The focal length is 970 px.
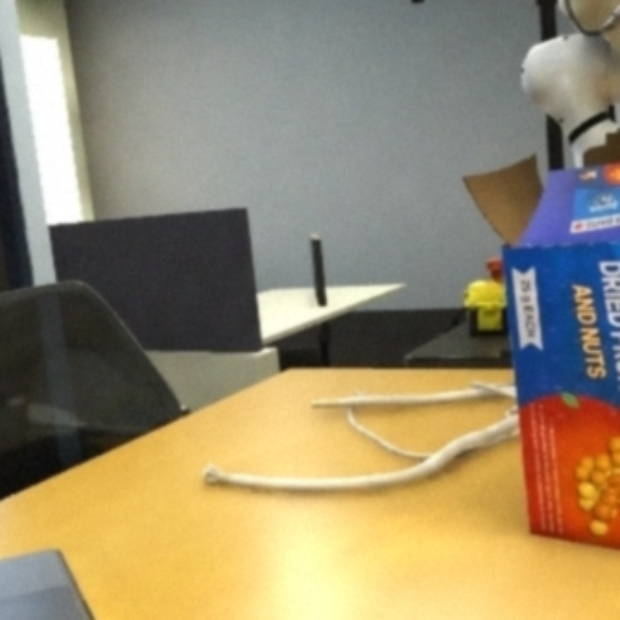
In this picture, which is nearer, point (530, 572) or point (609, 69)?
point (530, 572)

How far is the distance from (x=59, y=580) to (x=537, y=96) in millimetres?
1047

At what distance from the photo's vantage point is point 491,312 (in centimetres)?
155.9

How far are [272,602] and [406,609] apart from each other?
3.87 inches

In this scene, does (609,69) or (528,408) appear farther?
(609,69)

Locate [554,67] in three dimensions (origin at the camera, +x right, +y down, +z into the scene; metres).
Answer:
(0.361, -0.357, 1.436)

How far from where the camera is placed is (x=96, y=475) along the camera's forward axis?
1042 millimetres

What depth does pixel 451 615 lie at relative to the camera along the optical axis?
0.63 metres

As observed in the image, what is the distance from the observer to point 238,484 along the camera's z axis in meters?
0.94

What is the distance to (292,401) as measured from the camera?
1295 millimetres

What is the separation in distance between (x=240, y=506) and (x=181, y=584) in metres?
0.17

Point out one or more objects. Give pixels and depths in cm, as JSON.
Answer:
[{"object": "thick white rope", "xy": [464, 441], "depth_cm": 96.1}]

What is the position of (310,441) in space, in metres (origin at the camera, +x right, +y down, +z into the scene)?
(0.001, 0.149, 1.087)

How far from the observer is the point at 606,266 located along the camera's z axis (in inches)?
26.67

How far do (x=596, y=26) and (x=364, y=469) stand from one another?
2.462 ft

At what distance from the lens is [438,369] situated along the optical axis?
1399mm

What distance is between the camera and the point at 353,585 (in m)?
0.69

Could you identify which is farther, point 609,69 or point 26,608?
point 609,69
